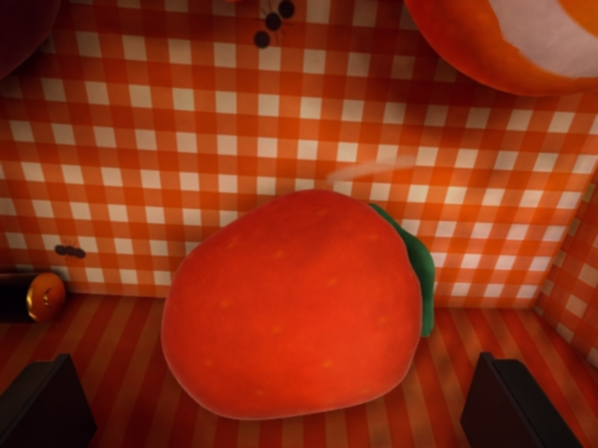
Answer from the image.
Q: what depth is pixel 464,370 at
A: 4 in
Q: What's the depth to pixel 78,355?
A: 4 in
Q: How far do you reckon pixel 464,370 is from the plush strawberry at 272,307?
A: 3 in
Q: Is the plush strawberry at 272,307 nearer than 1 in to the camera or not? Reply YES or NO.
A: NO
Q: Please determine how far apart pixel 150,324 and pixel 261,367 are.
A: 2 in
